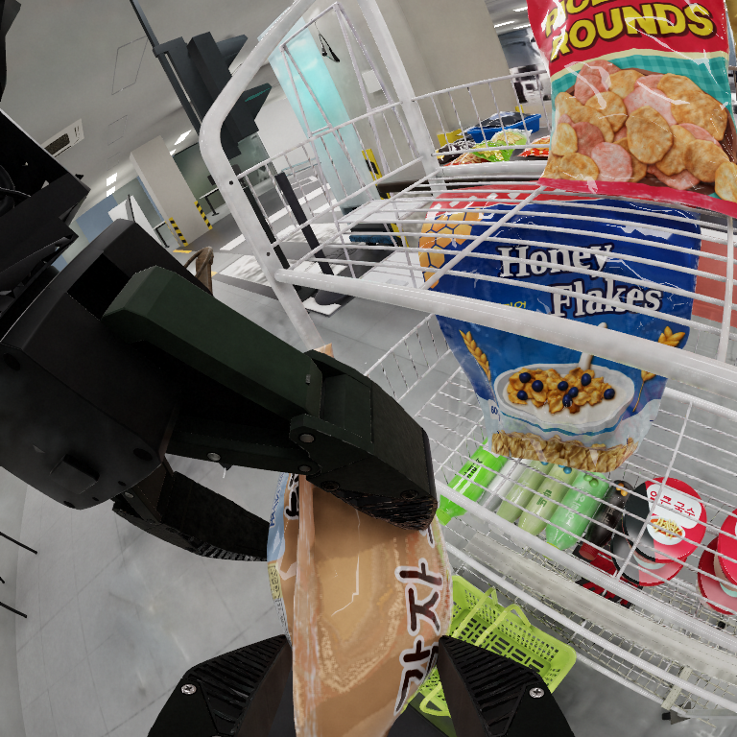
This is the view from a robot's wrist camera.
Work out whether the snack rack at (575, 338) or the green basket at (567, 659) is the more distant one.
green basket
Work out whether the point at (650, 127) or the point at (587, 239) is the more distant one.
point at (587, 239)
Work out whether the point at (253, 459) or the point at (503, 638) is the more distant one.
point at (503, 638)
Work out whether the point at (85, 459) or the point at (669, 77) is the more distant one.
point at (669, 77)
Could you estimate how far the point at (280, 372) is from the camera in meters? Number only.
0.089
